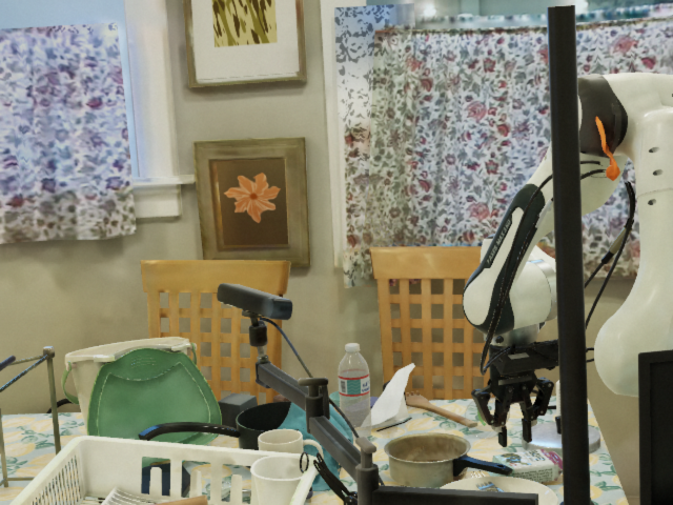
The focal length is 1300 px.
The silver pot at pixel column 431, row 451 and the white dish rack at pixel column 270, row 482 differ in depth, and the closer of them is the white dish rack.
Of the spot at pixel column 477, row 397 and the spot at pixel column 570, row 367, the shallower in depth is the spot at pixel column 570, row 367.
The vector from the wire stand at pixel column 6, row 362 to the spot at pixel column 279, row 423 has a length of 0.58m.
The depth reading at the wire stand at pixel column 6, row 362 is 2.38m.
